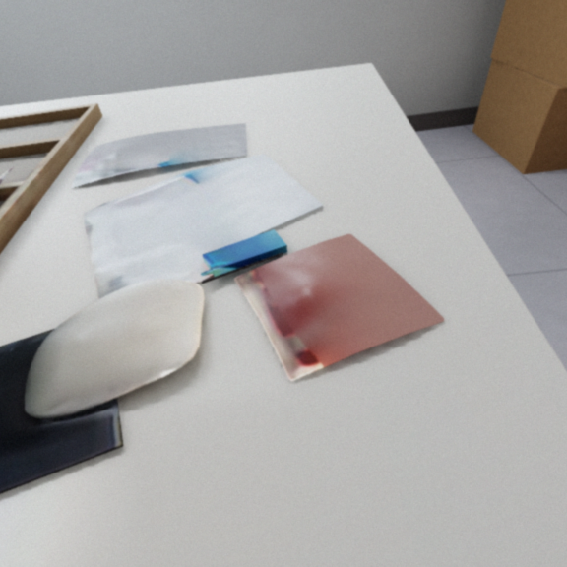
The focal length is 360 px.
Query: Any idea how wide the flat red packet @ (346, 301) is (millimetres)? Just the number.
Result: 103
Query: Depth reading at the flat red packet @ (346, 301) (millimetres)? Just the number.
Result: 238
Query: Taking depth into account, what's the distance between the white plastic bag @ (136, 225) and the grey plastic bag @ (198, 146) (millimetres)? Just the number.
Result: 170
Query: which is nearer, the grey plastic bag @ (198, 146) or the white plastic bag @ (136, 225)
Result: white plastic bag
